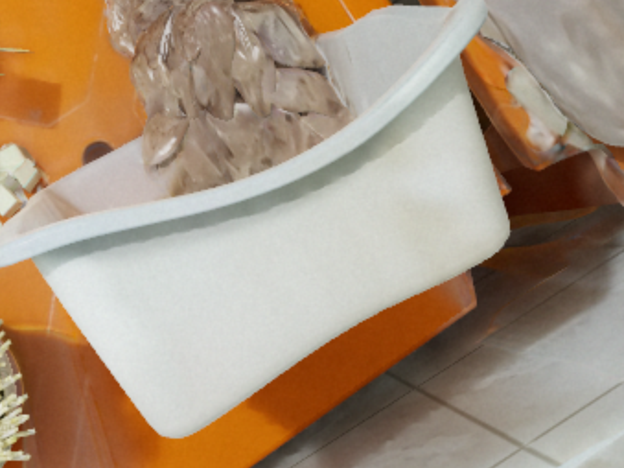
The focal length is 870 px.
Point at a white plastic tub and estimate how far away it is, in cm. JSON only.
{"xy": [328, 264], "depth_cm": 57.0}
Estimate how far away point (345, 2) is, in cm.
93.4
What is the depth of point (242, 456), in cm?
94.6
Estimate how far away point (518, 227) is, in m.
1.49
